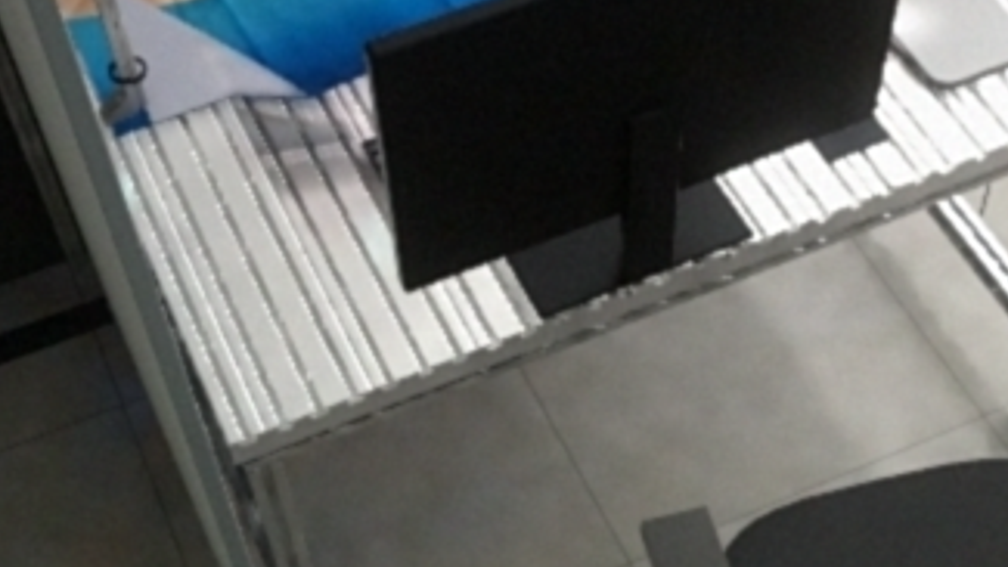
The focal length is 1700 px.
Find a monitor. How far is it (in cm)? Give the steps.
Location: (575, 131)
Opposite edges: (387, 202), (892, 26)
Size in the image = √((892 - 387)² + (202 - 26)²) = 535 px
Physical size ≈ 53.9 cm
Depth = focal length · physical size / size in the image = 1700 · 53.9 / 535 = 171.3 cm
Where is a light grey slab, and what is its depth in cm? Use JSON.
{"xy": [947, 1], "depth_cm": 201.1}
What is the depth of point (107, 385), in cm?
273.3
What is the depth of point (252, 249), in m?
1.898
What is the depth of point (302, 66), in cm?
204.6
